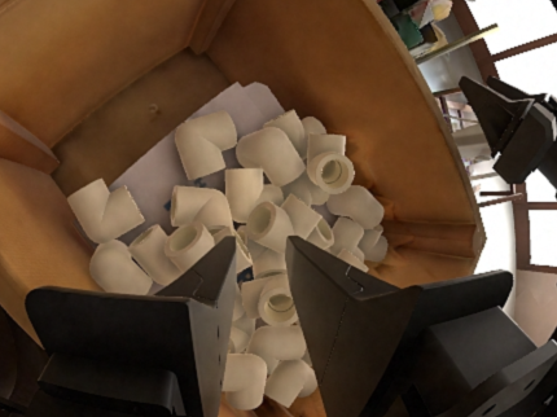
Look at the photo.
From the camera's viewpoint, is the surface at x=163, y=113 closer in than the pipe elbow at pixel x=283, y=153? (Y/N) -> N
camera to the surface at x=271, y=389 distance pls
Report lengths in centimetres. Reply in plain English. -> In this image, the depth of the surface at x=271, y=389 is roughly 22.6 centimetres.
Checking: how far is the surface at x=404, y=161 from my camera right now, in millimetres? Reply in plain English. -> The range from the camera to the surface at x=404, y=161 is 273 millimetres.
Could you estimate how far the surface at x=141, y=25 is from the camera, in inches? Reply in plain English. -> The surface at x=141, y=25 is at a depth of 8.2 inches.
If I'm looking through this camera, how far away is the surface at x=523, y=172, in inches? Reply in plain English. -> The surface at x=523, y=172 lies at roughly 6.3 inches from the camera.
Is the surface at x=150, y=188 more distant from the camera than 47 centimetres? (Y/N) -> N
